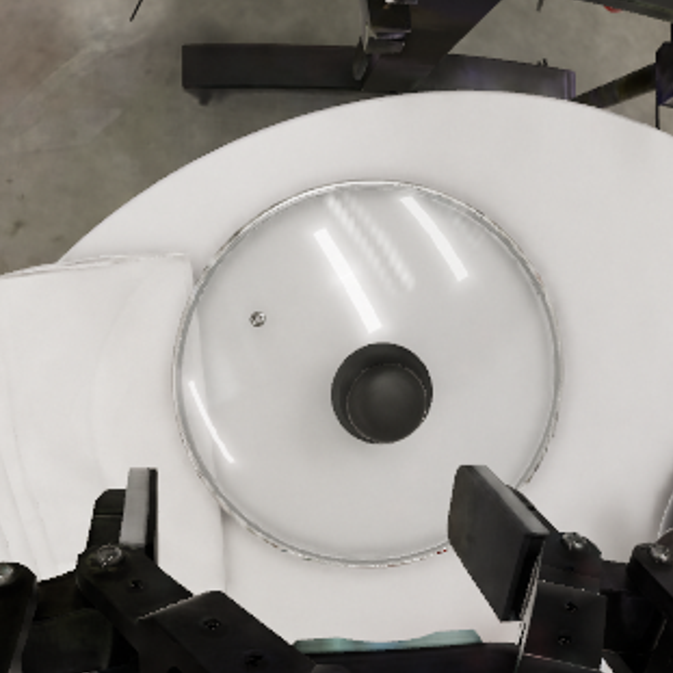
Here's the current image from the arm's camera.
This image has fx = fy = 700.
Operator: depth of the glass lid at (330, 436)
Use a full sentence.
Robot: The distance between the lens and the glass lid at (330, 436) is 411 mm.
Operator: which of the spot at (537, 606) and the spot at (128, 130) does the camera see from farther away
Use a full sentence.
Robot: Comparing how far the spot at (537, 606) and the spot at (128, 130) are from the camera, the farther is the spot at (128, 130).
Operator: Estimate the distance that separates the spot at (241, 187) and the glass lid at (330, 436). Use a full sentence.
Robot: A string stretched from the spot at (241, 187) to the glass lid at (330, 436) would measure 156 mm.
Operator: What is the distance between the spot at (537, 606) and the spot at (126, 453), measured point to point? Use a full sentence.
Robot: As the crow flies, the spot at (537, 606) to the spot at (126, 453) is 369 mm.
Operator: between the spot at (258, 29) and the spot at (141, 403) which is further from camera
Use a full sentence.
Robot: From the camera's viewpoint, the farther of the spot at (258, 29) and the spot at (141, 403) is the spot at (258, 29).
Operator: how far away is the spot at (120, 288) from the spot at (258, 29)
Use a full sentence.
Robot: Measured point to point, the spot at (258, 29) and the spot at (120, 288) are 838 mm apart.
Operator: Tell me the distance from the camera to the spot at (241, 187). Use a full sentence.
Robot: In camera coordinates, the spot at (241, 187) has a depth of 412 mm.
